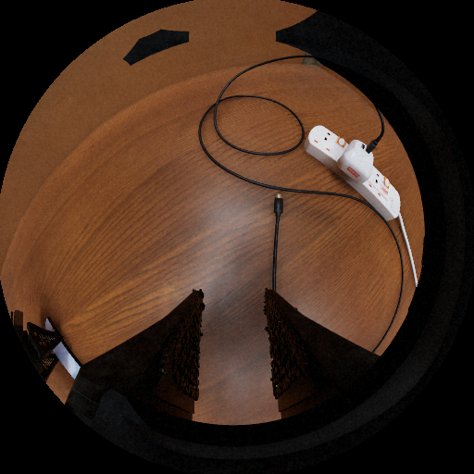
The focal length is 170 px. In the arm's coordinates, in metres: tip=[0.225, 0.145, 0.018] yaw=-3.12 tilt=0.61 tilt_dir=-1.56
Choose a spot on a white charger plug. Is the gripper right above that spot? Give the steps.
White charger plug: pixel (357, 171)
Going straight down, the gripper lands at: (233, 284)
Gap right in the image ≈ 0.165 m
Gap up in the image ≈ 0.131 m
Image right, in the arm's axes = (cos(yaw), sin(yaw)) = (cos(-3.12), sin(-3.12)) = (-1.000, -0.022)
Image up, in the arm's axes = (-sin(yaw), cos(yaw)) = (0.022, -1.000)
Move = gap right × image right + gap up × image up = 0.165 × (-1.000, -0.022) + 0.131 × (0.022, -1.000) = (-0.162, -0.135) m
Target = tip + move = (0.225, 0.145) + (-0.162, -0.135) = (0.063, 0.010) m
Distance to move = √((-0.162)² + (-0.135)²) = 0.211 m
Lined up (within 0.02 m)? 0.211 ≥ 0.02, so no
